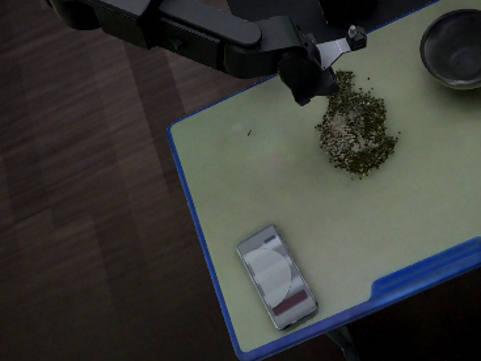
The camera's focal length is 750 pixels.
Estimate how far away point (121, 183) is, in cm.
228.9
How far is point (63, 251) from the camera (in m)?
2.246
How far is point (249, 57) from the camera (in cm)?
102.5
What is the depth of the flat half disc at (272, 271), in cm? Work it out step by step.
Real span ≈ 9.1 cm
Edge pixels: (261, 248), (285, 297)
Span in pixels = sqrt((285 - 261)^2 + (297 - 248)^2) = 55 px
Distance = focal length * real span / span in pixels = 750 * 9.1 / 55 = 124.1 cm
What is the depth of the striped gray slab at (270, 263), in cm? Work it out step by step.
Real span ≈ 16.2 cm
Edge pixels: (255, 232), (299, 320)
Span in pixels = sqrt((299 - 255)^2 + (320 - 232)^2) = 98 px
Distance = focal length * real span / span in pixels = 750 * 16.2 / 98 = 124.0 cm
